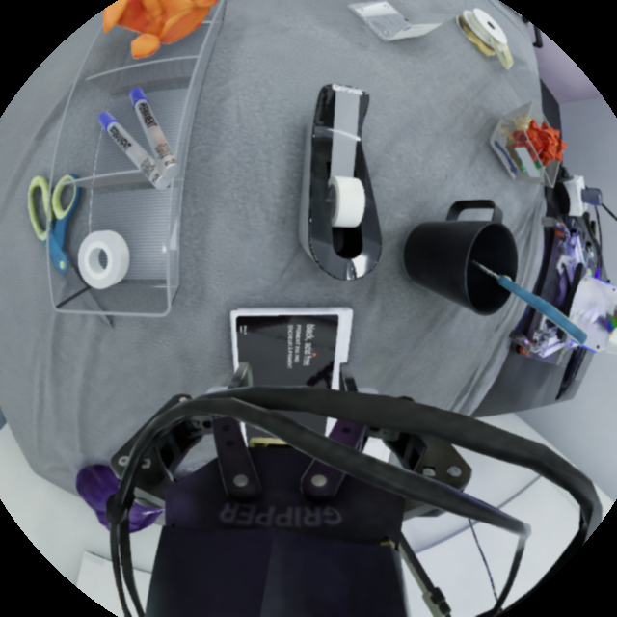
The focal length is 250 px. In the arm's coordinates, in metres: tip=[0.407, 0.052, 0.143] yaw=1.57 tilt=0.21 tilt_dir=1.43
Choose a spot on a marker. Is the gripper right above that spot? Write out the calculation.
Marker: pixel (152, 125)
Going straight down, the gripper lands at: (282, 331)
Offset right in the image ~ -0.103 m
Offset up in the image ~ 0.187 m
Image right, in the arm's axes = (cos(yaw), sin(yaw)) = (cos(1.57), sin(1.57)) = (0.001, 1.000)
Image up, in the arm's axes = (-sin(yaw), cos(yaw)) = (-1.000, 0.001)
Move = offset right * image right + offset up * image up = -0.103 * (0.001, 1.000) + 0.187 * (-1.000, 0.001) = (-0.187, -0.103) m
Goal = tip + move = (0.407, 0.052) + (-0.187, -0.103) = (0.220, -0.051) m
Length of the move = sqrt((-0.187)**2 + (-0.103)**2) = 0.213 m
Lined up (within 0.02 m)? 0.213 >= 0.02, so no
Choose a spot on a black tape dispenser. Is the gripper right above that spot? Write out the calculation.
Black tape dispenser: pixel (335, 150)
Going straight down, the gripper lands at: (282, 331)
Offset right in the image ~ 0.040 m
Offset up in the image ~ 0.160 m
Image right, in the arm's axes = (cos(yaw), sin(yaw)) = (cos(1.57), sin(1.57)) = (0.001, 1.000)
Image up, in the arm's axes = (-sin(yaw), cos(yaw)) = (-1.000, 0.001)
Move = offset right * image right + offset up * image up = 0.040 * (0.001, 1.000) + 0.160 * (-1.000, 0.001) = (-0.160, 0.040) m
Goal = tip + move = (0.407, 0.052) + (-0.160, 0.040) = (0.247, 0.092) m
Length of the move = sqrt((-0.160)**2 + 0.040**2) = 0.165 m
Lined up (within 0.02 m)? 0.165 >= 0.02, so no
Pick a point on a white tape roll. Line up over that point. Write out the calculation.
White tape roll: pixel (112, 274)
Going straight down, the gripper lands at: (282, 331)
Offset right in the image ~ -0.160 m
Offset up in the image ~ 0.069 m
Image right, in the arm's axes = (cos(yaw), sin(yaw)) = (cos(1.57), sin(1.57)) = (0.001, 1.000)
Image up, in the arm's axes = (-sin(yaw), cos(yaw)) = (-1.000, 0.001)
Move = offset right * image right + offset up * image up = -0.160 * (0.001, 1.000) + 0.069 * (-1.000, 0.001) = (-0.069, -0.160) m
Goal = tip + move = (0.407, 0.052) + (-0.069, -0.160) = (0.338, -0.108) m
Length of the move = sqrt((-0.069)**2 + (-0.160)**2) = 0.174 m
Already lined up (within 0.02 m)? 0.174 >= 0.02, so no
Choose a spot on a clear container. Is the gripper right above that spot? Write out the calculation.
Clear container: pixel (509, 134)
Going straight down, the gripper lands at: (282, 331)
Offset right in the image ~ 0.286 m
Offset up in the image ~ 0.251 m
Image right, in the arm's axes = (cos(yaw), sin(yaw)) = (cos(1.57), sin(1.57)) = (0.001, 1.000)
Image up, in the arm's axes = (-sin(yaw), cos(yaw)) = (-1.000, 0.001)
Move = offset right * image right + offset up * image up = 0.286 * (0.001, 1.000) + 0.251 * (-1.000, 0.001) = (-0.251, 0.286) m
Goal = tip + move = (0.407, 0.052) + (-0.251, 0.286) = (0.156, 0.338) m
Length of the move = sqrt((-0.251)**2 + 0.286**2) = 0.381 m
Lined up (within 0.02 m)? 0.381 >= 0.02, so no
